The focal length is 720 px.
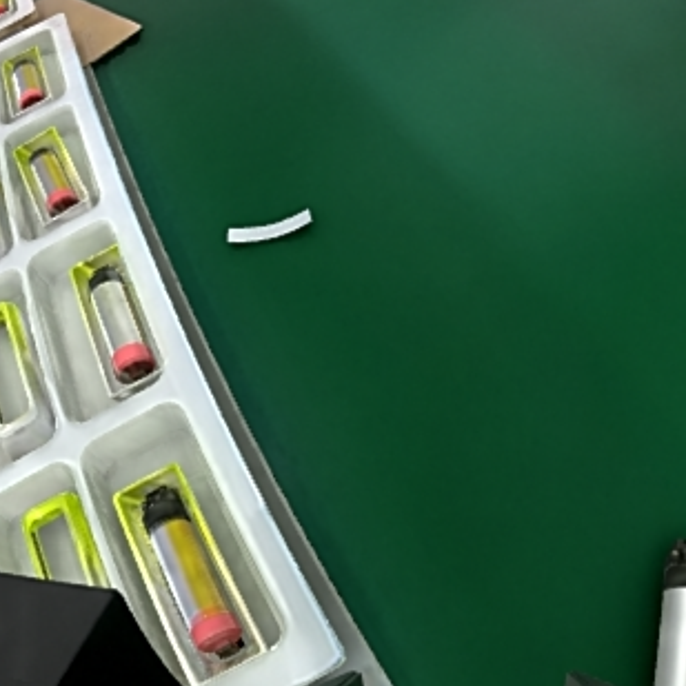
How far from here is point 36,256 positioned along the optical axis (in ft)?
1.06

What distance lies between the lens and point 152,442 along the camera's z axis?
27.6cm

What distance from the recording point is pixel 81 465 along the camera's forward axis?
0.845 ft

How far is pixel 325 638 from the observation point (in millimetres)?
211

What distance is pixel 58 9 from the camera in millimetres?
504

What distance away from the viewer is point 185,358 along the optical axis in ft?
0.90

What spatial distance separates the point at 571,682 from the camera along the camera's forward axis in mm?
134

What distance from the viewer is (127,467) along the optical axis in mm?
274
